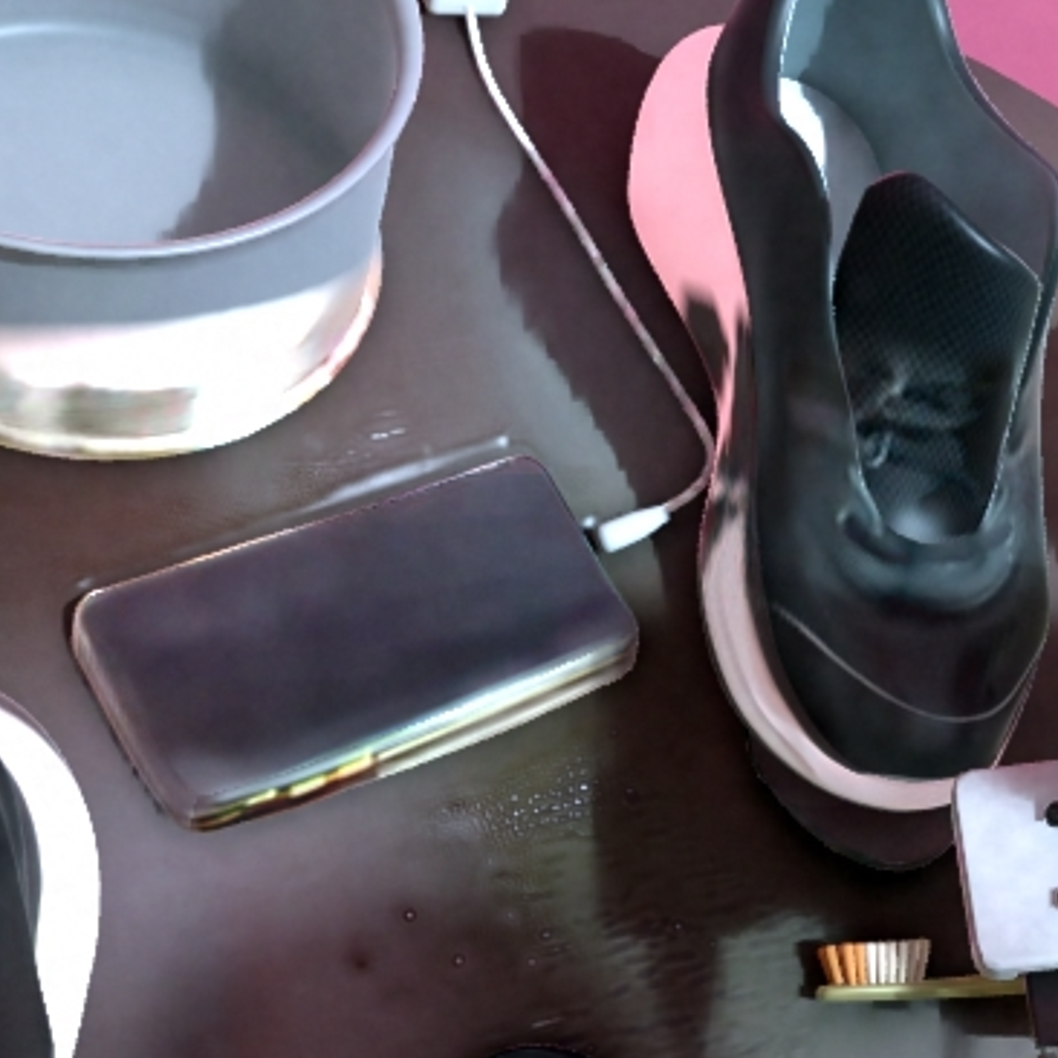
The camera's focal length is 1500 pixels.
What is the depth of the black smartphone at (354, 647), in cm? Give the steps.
True size ~ 14.8 cm
Opposite edges: (113, 726), (604, 567)
Size in pixels = sqrt((604 - 113)**2 + (726 - 567)**2) = 516 px
Depth = focal length * true size / size in pixels = 1500 * 14.8 / 516 = 43.0 cm
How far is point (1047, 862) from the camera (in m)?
0.339
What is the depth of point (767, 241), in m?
0.429
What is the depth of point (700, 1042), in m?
0.425
